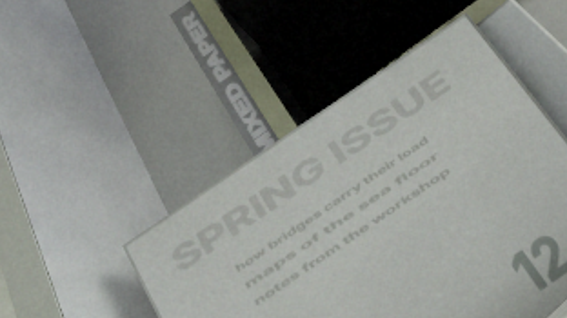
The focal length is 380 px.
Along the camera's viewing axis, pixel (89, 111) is 33.0 cm out.
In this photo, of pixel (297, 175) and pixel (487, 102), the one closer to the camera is pixel (487, 102).
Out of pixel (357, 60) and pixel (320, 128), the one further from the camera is pixel (357, 60).
